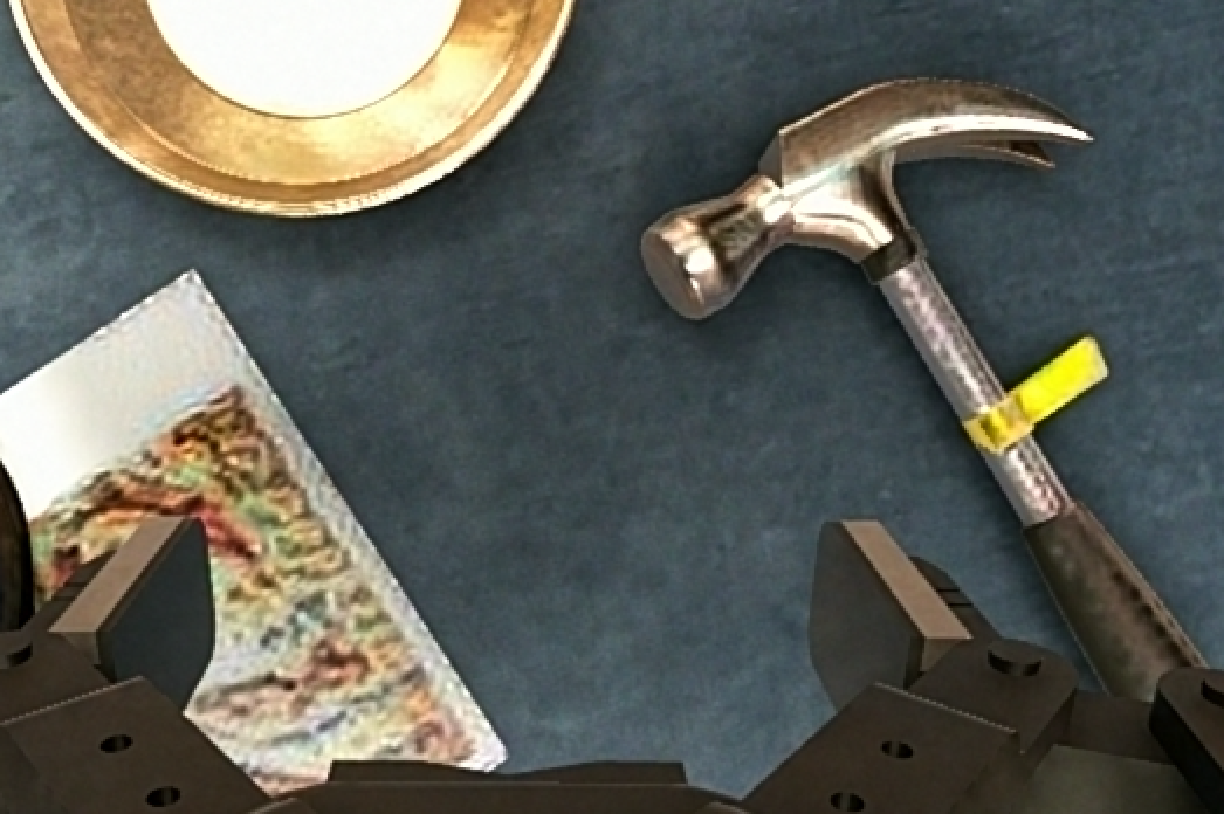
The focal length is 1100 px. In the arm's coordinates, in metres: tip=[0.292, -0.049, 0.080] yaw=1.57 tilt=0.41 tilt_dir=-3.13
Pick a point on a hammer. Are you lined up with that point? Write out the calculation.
Hammer: at (810, 192)
Going straight down, the gripper lands at: (516, 558)
Error right in the picture ≈ 0.067 m
Error up in the picture ≈ 0.085 m
Picture right, in the arm's axes = (cos(yaw), sin(yaw)) = (cos(1.57), sin(1.57)) = (0.001, 1.000)
Picture up, in the arm's axes = (-sin(yaw), cos(yaw)) = (-1.000, 0.001)
Move = error right × picture right + error up × picture up = 0.067 × (0.001, 1.000) + 0.085 × (-1.000, 0.001) = (-0.085, 0.067) m
Goal = tip + move = (0.292, -0.049) + (-0.085, 0.067) = (0.207, 0.018) m
Length of the move = √((-0.085)² + 0.067²) = 0.108 m
Lined up (within 0.02 m)? 0.108 ≥ 0.02, so no
